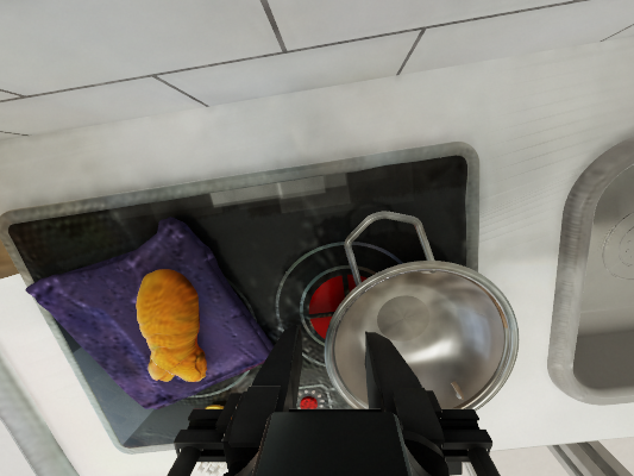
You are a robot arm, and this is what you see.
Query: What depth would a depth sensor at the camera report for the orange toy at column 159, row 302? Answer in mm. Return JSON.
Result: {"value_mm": 124}
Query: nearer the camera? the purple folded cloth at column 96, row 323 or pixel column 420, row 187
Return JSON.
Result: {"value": "pixel column 420, row 187"}
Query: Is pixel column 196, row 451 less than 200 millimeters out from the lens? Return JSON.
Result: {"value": true}
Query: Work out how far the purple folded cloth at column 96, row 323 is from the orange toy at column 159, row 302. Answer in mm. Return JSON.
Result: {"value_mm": 57}
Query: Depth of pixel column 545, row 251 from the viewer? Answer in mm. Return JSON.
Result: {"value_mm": 121}
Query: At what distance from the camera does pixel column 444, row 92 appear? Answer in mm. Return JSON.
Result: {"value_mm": 107}
